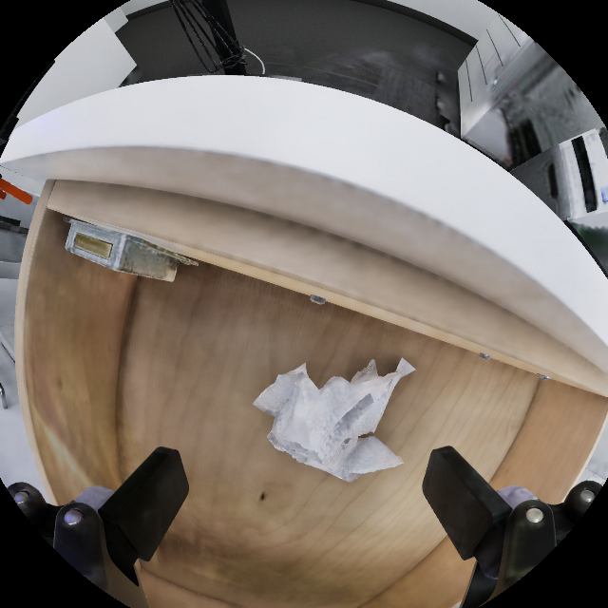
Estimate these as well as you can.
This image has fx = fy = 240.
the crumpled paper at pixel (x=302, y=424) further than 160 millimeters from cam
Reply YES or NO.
NO
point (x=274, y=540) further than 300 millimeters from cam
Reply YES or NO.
NO
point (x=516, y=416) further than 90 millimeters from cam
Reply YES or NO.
YES
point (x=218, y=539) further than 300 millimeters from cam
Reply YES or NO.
NO
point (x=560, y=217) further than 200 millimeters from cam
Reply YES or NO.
YES
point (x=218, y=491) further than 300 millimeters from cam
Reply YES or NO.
NO
